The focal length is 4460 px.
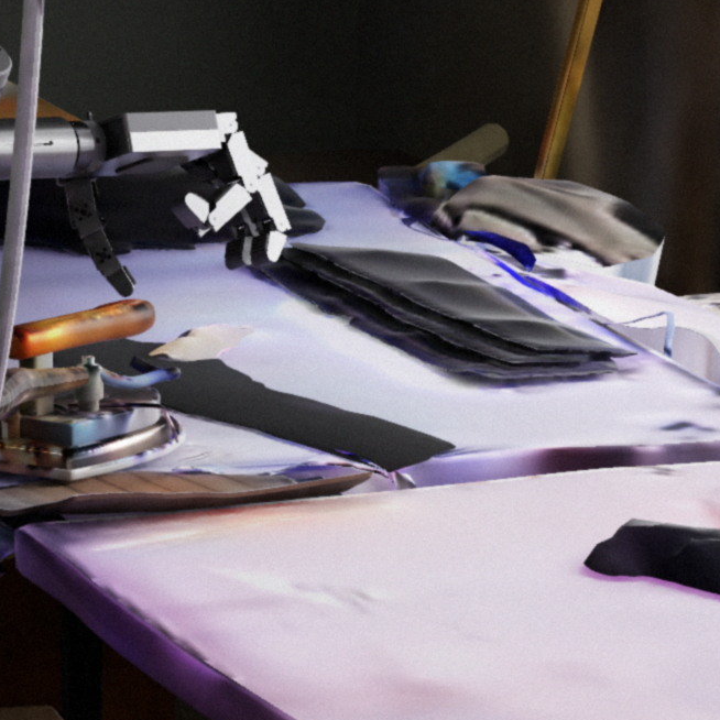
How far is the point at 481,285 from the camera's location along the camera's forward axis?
4279mm

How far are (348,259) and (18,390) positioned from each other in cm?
91.9

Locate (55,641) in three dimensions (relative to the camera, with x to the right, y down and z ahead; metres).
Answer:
(-0.343, 0.317, 5.021)

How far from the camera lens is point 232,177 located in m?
3.75

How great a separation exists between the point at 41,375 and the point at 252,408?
31.6 centimetres

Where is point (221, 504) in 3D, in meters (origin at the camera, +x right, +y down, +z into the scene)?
(-0.107, 0.112, 3.462)

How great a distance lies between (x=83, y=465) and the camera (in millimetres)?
3561

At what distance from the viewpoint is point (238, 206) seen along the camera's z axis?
3741mm

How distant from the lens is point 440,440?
371.9cm

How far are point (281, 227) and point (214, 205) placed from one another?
0.315 feet

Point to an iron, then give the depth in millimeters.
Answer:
(131, 410), 3622 millimeters

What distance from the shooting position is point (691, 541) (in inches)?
128.29

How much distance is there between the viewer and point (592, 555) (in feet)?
10.72

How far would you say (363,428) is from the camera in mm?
3751
